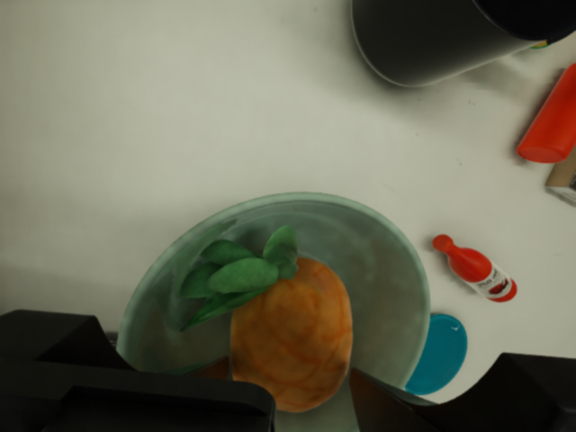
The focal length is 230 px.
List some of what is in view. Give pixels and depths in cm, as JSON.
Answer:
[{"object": "orange pineapple plushie", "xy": [299, 308], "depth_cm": 12.0}, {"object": "red bottle", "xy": [500, 289], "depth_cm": 22.9}]

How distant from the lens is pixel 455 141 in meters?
0.217

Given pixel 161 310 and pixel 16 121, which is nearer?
pixel 161 310

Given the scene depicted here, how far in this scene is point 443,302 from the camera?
26.0 centimetres

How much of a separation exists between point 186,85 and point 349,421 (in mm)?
251

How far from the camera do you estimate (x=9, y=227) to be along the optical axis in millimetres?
153

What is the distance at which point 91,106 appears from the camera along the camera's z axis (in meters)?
0.149

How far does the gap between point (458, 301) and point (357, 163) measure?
0.209 m

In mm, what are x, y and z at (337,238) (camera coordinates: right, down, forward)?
(37, 17, 168)

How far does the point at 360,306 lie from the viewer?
0.586 ft

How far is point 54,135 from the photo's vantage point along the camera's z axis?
0.148m

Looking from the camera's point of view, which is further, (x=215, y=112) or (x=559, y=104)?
(x=559, y=104)

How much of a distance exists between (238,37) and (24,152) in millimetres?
159

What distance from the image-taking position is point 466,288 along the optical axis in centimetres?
26.3

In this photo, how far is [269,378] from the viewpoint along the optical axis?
11.9 centimetres

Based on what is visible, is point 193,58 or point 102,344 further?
point 193,58

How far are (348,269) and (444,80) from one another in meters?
0.185

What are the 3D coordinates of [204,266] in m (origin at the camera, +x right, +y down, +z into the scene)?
(-0.050, 0.031, 0.139)
